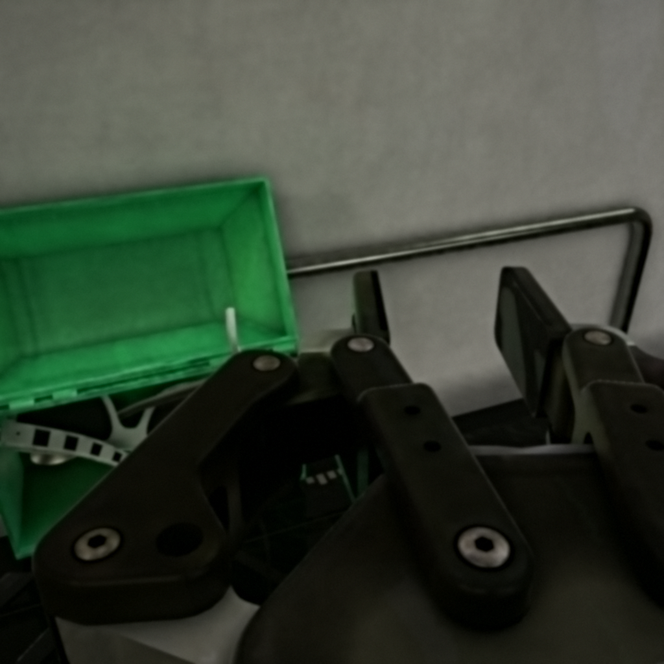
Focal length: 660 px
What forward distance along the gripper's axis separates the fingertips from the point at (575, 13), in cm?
22.1 centimeters
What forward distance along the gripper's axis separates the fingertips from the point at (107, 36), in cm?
14.0 centimeters
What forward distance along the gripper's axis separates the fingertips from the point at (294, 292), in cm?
17.0 centimeters
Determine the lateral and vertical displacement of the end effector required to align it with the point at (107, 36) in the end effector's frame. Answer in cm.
11.5 centimeters to the left and 5.4 centimeters up
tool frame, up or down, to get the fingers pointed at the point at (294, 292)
down
